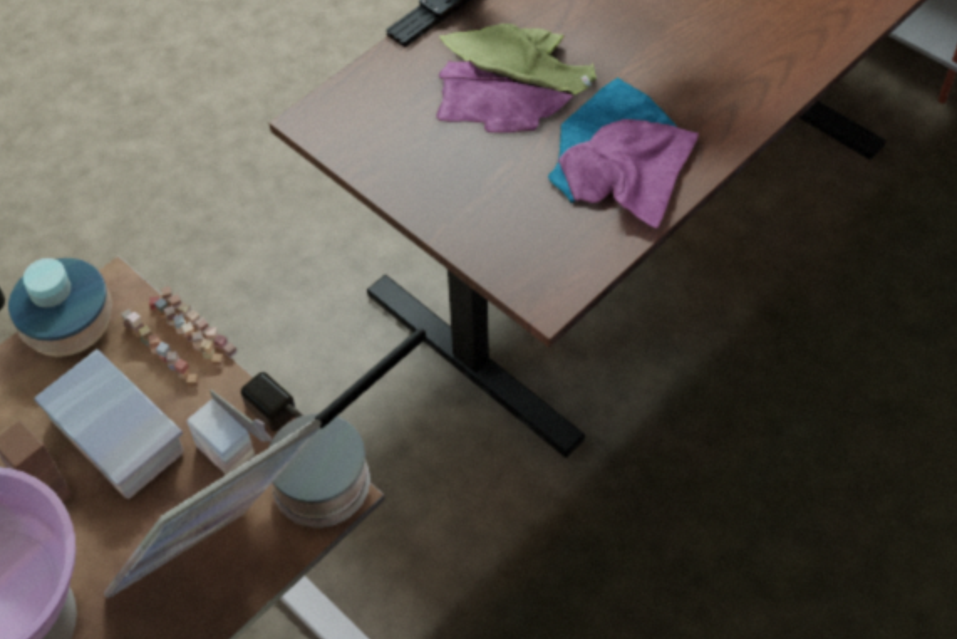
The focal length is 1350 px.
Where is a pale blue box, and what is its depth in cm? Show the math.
Pixel: (106, 413)
Opposite edges: (77, 445), (137, 388)
Size in the image = sqrt((137 - 77)^2 + (445 - 388)^2) = 83 px
Actual size: about 14.3 cm
Distance = focal length * actual size / size in the image = 1350 * 14.3 / 83 = 232.6 cm
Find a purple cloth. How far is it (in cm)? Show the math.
Pixel: (661, 151)
Opposite edges: (576, 145), (675, 180)
Size in the image = sqrt((675 - 576)^2 + (180 - 145)^2) = 105 px
Actual size: about 20.9 cm
Distance = focal length * actual size / size in the image = 1350 * 20.9 / 105 = 268.7 cm
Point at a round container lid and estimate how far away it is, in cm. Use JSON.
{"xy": [87, 299], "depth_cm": 251.7}
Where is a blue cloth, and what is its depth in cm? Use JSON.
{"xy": [617, 104], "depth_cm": 284.8}
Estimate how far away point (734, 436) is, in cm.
317.2
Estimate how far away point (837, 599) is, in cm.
291.2
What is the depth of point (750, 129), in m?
2.791
